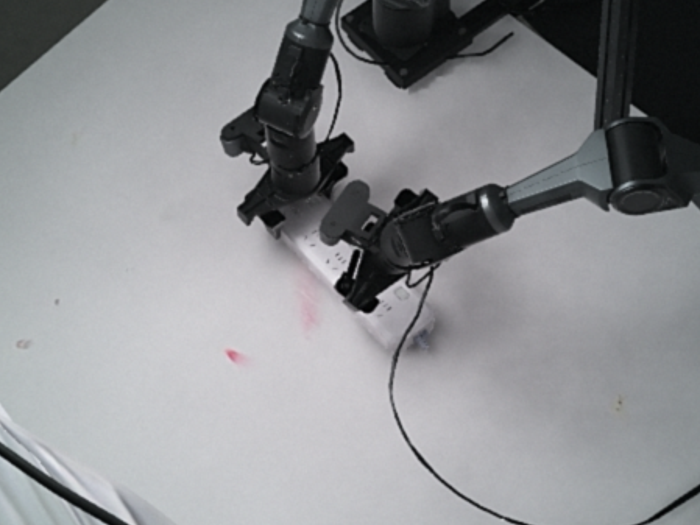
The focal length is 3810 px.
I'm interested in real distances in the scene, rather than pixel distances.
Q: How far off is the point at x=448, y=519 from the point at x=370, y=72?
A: Looks like 2.1ft.
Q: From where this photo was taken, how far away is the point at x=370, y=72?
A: Its depth is about 15.4ft.
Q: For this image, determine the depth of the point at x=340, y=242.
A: 14.8ft from the camera.
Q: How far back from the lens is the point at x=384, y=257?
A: Around 14.2ft.
